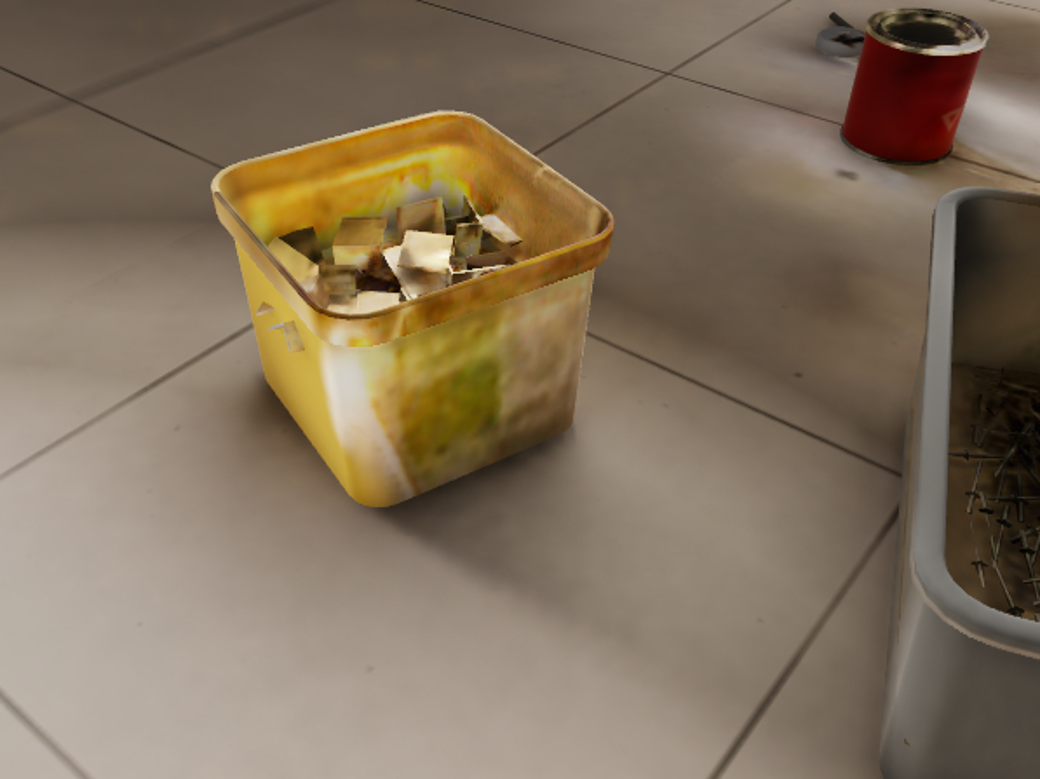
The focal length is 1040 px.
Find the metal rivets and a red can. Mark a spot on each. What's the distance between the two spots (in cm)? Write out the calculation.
Metal rivets: pixel (1018, 549), depth ≈ 37.4 cm
Red can: pixel (901, 91), depth ≈ 63.0 cm
Difference in the image plane ≈ 24.7 cm
Depth difference = 63.0 - 37.4 = 25.6 cm
Straight-line distance = √(difference in the image plane² + depth difference²) = √(24.7² + 25.6²) = 35.6 cm
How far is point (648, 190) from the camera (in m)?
0.633
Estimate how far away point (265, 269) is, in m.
0.397
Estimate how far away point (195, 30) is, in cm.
83.5
